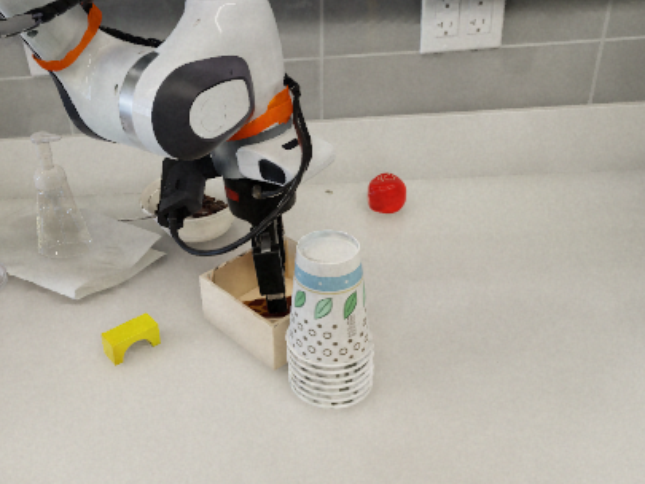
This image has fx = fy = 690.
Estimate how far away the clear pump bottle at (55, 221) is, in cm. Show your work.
Physical size ≈ 6.5 cm
Opposite edges: (36, 226), (82, 216)
Apparent size = √((82 − 36)² + (226 − 216)²) = 47 px
Depth = focal length × physical size / apparent size = 690 × 6.5 / 47 = 95.4 cm
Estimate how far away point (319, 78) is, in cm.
105.0
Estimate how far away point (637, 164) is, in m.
1.08
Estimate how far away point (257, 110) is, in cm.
65.2
